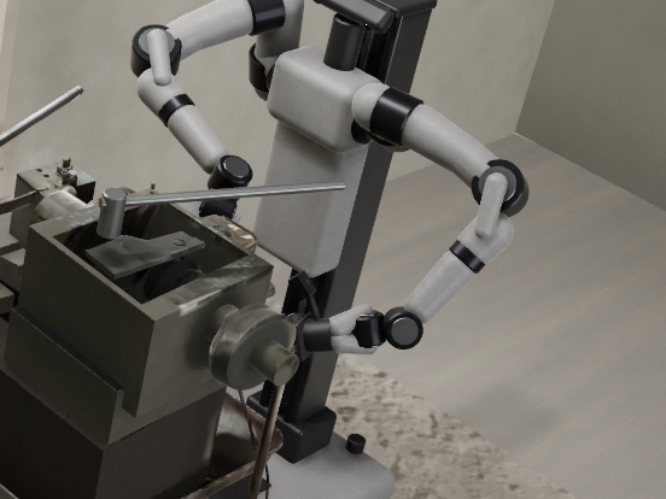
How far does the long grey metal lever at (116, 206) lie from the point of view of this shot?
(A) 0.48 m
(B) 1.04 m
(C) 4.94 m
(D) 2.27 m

(D)

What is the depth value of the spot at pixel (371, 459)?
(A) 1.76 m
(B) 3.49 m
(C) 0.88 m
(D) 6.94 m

(B)

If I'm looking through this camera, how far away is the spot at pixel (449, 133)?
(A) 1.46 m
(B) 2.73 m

(B)

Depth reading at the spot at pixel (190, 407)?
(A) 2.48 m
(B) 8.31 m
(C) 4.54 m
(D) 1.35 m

(A)

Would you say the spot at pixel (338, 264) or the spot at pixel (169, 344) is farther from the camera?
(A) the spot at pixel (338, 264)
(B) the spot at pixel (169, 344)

(A)

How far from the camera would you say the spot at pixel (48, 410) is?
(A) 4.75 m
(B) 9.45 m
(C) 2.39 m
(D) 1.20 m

(C)

